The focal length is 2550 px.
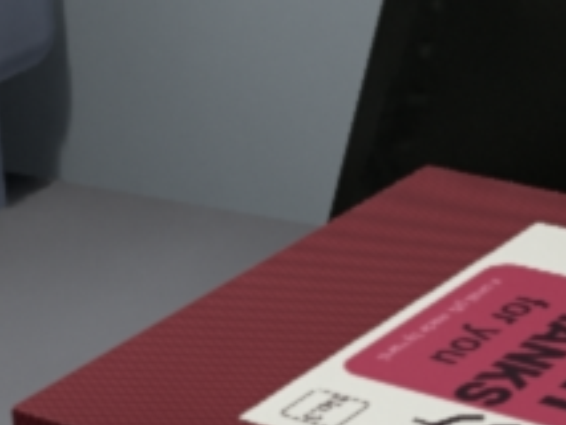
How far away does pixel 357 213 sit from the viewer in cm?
40.6

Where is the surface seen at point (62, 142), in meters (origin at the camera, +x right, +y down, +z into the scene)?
(-0.189, -0.060, 2.183)

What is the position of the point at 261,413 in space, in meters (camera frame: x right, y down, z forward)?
(-0.003, 0.027, 0.341)

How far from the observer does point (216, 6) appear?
6.714ft

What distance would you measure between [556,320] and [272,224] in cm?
170.8

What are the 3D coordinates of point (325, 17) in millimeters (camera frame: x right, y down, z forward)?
(33, -153, 1993)

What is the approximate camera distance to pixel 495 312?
0.369m

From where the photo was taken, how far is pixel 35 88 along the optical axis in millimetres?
2179

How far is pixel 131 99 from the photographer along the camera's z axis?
2.126 m

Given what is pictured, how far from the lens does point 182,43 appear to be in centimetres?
207.8

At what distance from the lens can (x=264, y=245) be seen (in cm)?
203.0

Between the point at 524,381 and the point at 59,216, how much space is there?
178.4 cm

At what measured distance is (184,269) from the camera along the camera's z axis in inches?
78.44

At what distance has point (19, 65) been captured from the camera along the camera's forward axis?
2.060m
